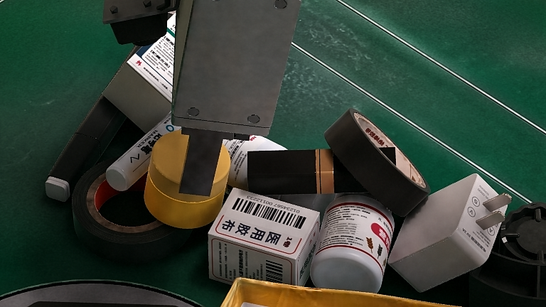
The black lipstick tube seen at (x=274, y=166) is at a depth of nine hundred ninety-six millimetres.
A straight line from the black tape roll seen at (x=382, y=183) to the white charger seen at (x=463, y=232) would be fifty millimetres long.
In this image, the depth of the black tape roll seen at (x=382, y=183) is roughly nine hundred eighty-four millimetres.
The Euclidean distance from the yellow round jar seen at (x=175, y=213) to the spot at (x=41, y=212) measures eighty-two millimetres.
